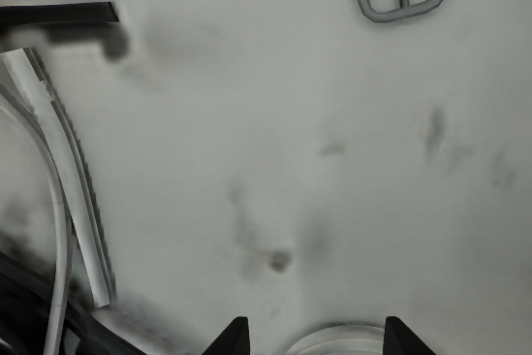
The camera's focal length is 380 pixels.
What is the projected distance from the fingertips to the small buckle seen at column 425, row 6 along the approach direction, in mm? 23 millimetres
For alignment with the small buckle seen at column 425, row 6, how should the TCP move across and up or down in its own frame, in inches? right by 1.0 inches, up by 3.2 inches
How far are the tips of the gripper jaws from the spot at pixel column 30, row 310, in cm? 10.4 centimetres
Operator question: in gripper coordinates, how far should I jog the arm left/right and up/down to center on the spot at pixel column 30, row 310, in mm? left by 99 millimetres, down by 16 millimetres
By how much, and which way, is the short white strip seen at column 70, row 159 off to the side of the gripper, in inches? left by 2.9 inches
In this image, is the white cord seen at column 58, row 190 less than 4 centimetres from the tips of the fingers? no
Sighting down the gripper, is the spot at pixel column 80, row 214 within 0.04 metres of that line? no
